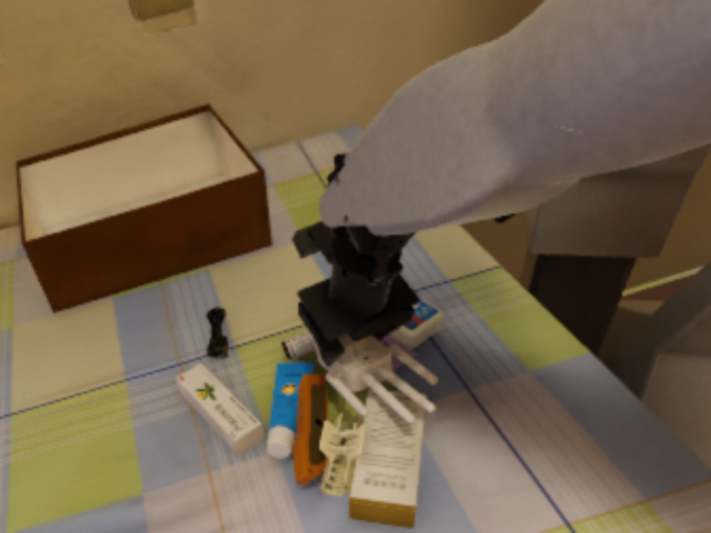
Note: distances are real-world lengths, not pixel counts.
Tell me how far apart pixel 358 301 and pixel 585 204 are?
39.6 centimetres

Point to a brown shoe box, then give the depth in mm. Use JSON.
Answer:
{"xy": [144, 187], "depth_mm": 1036}

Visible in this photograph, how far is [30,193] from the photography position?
0.939 meters

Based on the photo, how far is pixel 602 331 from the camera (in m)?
0.982

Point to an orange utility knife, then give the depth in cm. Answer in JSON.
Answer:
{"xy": [307, 421], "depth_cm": 60.0}

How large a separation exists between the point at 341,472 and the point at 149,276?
1.443 feet

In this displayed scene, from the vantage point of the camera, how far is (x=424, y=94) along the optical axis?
0.400 meters

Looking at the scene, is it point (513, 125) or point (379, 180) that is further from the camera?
point (379, 180)

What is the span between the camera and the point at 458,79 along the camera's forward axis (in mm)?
382

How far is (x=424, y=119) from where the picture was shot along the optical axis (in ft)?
1.318

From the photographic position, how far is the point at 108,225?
2.544ft

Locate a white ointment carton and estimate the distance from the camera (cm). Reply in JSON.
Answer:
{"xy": [214, 411], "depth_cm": 61.8}

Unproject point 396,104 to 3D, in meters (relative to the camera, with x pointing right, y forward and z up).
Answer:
(0.018, 0.419, 0.095)

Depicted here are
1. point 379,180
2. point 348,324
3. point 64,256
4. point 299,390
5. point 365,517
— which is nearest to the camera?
point 379,180

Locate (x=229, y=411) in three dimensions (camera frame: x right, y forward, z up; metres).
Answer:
(-0.142, 0.618, -0.159)

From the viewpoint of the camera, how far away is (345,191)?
0.473 metres

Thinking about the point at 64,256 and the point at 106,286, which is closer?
the point at 64,256

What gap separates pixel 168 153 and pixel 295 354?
50.4cm

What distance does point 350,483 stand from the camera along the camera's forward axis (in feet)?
1.815

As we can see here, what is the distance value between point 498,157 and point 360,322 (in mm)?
256
